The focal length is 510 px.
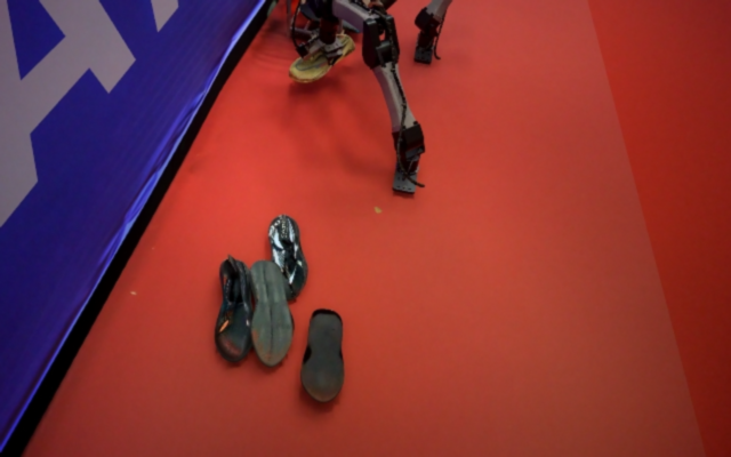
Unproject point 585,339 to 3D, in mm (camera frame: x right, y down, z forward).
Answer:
(567, 287, 1316)

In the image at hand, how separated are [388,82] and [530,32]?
114.6 centimetres

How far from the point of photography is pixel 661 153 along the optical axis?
1841 millimetres

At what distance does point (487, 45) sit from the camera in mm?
2170

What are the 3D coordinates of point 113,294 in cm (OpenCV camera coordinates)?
(-61.3, 16.0, 124.2)

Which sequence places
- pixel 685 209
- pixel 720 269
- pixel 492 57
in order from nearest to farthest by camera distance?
1. pixel 720 269
2. pixel 685 209
3. pixel 492 57

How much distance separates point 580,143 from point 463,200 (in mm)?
571

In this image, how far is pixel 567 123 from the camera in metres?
1.887

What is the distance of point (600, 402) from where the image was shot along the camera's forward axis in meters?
1.212

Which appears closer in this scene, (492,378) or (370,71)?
(492,378)

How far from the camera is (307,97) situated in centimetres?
180.6

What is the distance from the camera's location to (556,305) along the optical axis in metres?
1.373

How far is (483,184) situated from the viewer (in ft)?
5.359

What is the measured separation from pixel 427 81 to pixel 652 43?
118.7 cm

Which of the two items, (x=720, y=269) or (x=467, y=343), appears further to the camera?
(x=720, y=269)

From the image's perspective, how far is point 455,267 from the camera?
141.2cm

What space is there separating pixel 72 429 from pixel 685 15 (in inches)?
120.95
